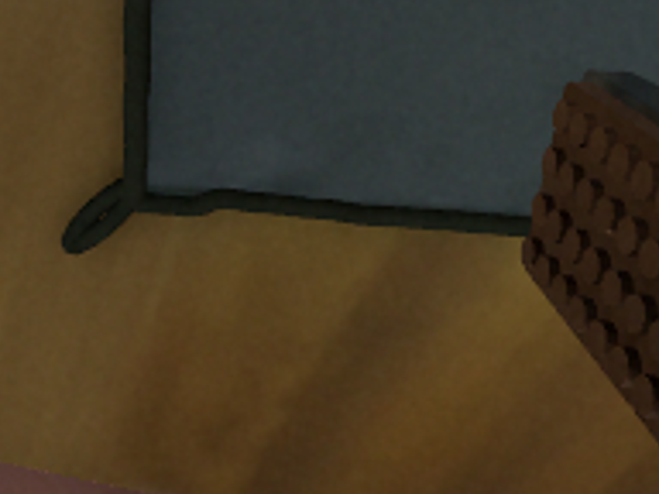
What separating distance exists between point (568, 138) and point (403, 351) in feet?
0.876

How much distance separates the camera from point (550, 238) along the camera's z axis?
9.2 centimetres

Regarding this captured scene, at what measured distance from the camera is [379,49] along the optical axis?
0.829 ft

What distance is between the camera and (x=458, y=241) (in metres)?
0.315

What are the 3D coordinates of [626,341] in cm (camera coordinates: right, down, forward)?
(2.3, 0.7, 8.0)

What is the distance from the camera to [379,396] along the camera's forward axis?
0.372m

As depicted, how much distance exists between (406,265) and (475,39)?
0.307 ft

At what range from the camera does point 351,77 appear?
0.847 ft

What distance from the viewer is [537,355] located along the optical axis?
35.9 cm

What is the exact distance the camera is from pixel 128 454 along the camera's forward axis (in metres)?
0.395

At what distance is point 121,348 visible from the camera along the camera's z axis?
1.130ft

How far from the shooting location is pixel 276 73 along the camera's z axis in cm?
25.5

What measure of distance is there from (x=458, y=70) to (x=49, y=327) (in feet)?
0.586

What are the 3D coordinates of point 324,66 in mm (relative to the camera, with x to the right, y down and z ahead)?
(-2, -51, 255)

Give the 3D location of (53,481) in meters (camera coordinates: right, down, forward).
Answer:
(-0.133, 0.114, 0.424)
